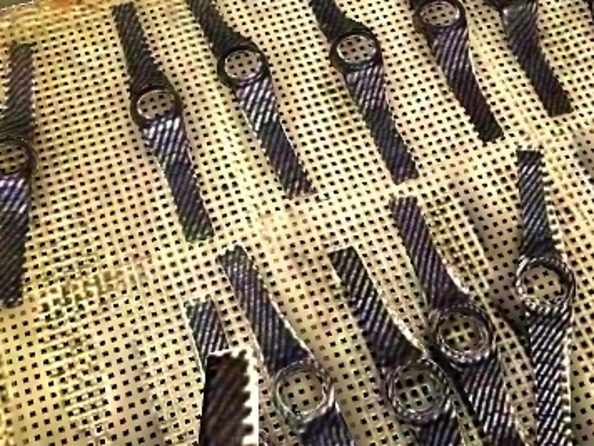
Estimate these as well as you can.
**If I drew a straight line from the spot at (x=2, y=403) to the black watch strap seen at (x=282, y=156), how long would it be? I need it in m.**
Roughly 0.240 m.

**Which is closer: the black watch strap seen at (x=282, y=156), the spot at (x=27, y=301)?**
Should be the spot at (x=27, y=301).

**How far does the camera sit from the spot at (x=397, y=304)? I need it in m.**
It's 0.358 m away.

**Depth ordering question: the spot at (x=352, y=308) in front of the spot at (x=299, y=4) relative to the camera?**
yes

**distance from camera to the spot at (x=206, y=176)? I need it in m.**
The depth is 0.388 m.

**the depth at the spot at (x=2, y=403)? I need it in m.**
It's 0.310 m away.

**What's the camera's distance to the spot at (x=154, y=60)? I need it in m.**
Roughly 0.421 m.

